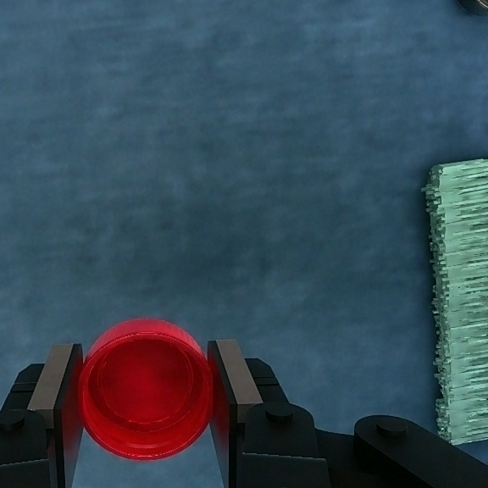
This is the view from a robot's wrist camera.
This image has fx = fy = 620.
I'm curious how wide the red cap seen at (163, 404) is.
A) 14.9cm B) 3.2cm C) 6.9cm
Answer: B)
What depth would a depth sensor at the camera report for the red cap seen at (163, 404)?
A) 34.2cm B) 15.7cm C) 7.2cm
Answer: B)
